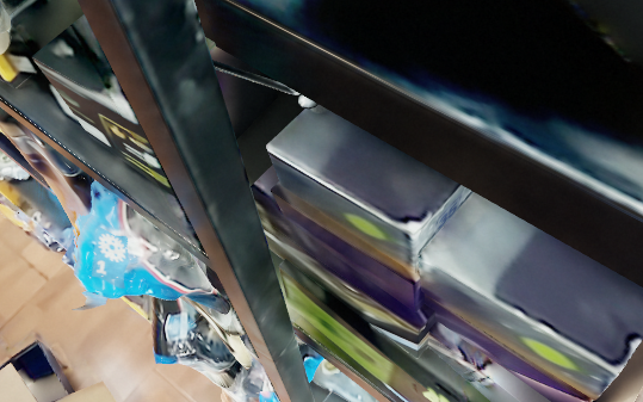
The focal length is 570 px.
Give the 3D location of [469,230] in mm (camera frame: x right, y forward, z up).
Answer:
(70, 276, -14)

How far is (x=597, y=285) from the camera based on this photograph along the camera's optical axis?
25.3 cm

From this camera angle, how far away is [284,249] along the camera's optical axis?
0.382 meters

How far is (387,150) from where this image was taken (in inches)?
11.13

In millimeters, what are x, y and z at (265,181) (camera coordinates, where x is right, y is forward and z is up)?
(-38, 384, 13)

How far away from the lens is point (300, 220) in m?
0.337

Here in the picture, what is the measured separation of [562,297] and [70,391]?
1539mm

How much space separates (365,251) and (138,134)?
0.759 feet

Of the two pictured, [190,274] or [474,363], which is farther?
[190,274]

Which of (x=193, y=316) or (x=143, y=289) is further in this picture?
(x=193, y=316)

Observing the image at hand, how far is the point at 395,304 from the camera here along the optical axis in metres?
0.324

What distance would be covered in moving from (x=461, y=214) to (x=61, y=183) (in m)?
0.550

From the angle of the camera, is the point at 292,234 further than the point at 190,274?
No

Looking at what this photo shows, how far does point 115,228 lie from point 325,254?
28.4 cm

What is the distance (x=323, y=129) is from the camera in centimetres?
29.6

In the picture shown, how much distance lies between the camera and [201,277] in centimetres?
54.6

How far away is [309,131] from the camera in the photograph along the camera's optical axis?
0.972 feet
